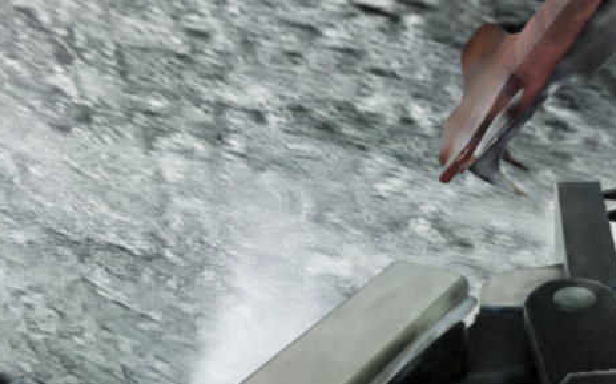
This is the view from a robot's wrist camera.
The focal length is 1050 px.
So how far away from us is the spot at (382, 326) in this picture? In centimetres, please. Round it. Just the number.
11

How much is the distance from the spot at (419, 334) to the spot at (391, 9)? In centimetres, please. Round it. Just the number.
10

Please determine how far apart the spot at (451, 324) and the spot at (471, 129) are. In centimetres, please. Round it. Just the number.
6

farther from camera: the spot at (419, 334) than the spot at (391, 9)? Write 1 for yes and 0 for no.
0

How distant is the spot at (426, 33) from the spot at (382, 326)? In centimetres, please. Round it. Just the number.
10

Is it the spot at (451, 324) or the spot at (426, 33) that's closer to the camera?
spot at (451, 324)

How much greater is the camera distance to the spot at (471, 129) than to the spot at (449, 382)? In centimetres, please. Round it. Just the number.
5

